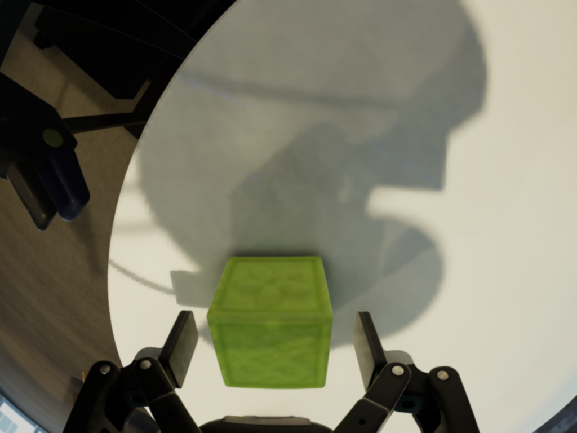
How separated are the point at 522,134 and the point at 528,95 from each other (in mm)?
27

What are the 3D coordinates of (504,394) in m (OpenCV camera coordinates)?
(0.290, 0.239, 0.239)

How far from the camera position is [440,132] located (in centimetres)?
13.2

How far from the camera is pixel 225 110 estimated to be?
0.130 meters

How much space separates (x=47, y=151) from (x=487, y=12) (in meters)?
0.307

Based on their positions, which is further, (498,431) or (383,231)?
(498,431)

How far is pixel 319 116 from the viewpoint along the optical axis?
0.432ft

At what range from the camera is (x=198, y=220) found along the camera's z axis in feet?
0.496

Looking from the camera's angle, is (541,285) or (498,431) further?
(498,431)

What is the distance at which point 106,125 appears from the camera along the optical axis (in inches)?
9.69

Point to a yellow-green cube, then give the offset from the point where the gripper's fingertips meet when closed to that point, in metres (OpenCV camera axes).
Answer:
(260, 317), offset (-0.004, -0.011, -0.041)

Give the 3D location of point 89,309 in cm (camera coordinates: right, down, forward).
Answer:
(-100.5, 47.2, 110.3)

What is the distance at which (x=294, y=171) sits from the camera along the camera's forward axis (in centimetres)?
14.1

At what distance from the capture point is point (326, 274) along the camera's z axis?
16.3 cm

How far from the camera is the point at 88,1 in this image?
0.215 metres

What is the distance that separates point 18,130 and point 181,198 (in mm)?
143

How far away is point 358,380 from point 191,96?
23.9 cm
